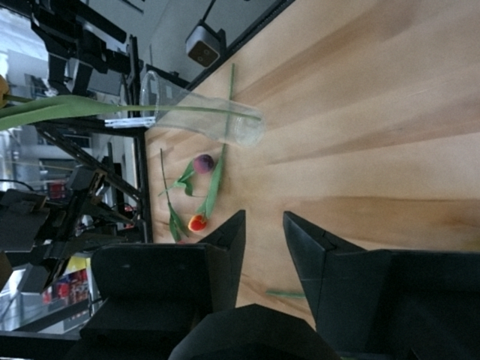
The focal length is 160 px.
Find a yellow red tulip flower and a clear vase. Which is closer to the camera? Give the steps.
Yellow red tulip flower: pixel (198, 223), depth ~ 31.1 cm
Clear vase: pixel (184, 107), depth ~ 14.0 cm
Comparison: 14.0 < 31.1
Answer: clear vase
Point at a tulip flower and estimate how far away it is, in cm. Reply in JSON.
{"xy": [77, 105], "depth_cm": 12.3}
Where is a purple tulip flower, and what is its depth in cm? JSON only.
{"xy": [200, 167], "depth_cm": 27.9}
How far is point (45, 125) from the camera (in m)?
0.401
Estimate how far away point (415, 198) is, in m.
0.128
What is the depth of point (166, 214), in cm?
47.0
